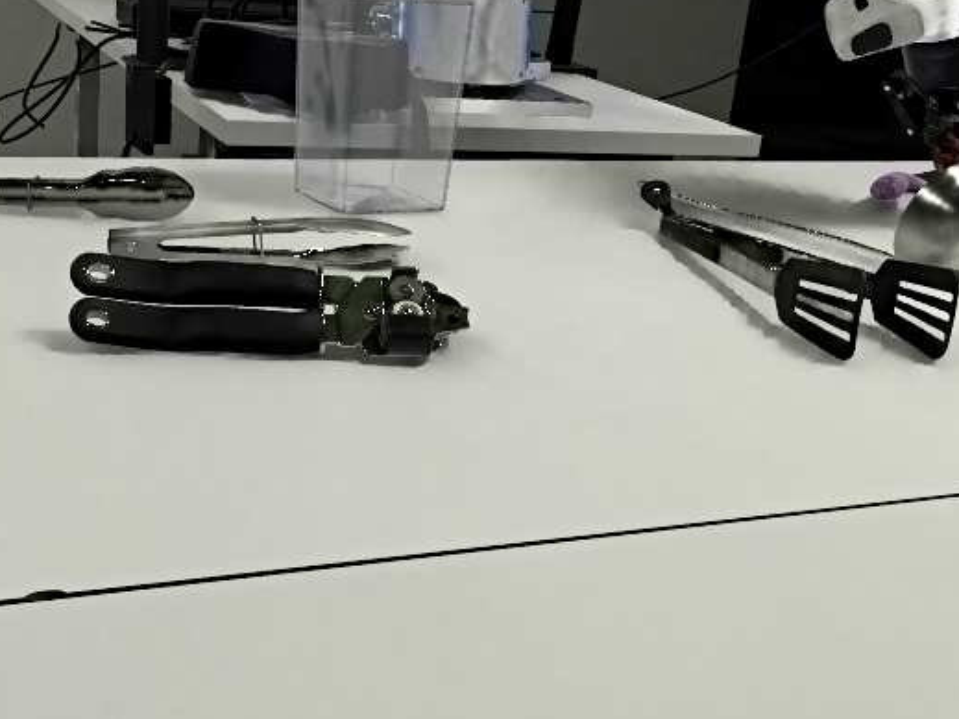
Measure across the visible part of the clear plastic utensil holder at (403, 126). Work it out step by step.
Real size ≈ 13.0 cm
Edges: (295, 95), (460, 104)
Apparent size = √((460 - 295)² + (104 - 95)²) = 165 px
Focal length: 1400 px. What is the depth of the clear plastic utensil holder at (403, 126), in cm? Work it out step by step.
Distance from the camera = focal length · real size / apparent size = 1400 · 13.0 / 165 = 110.3 cm
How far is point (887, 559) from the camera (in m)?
0.568
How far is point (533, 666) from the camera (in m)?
0.466
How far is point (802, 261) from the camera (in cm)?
85.0
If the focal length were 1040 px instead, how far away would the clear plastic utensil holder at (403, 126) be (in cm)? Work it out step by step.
Distance from the camera = focal length · real size / apparent size = 1040 · 13.0 / 165 = 81.9 cm
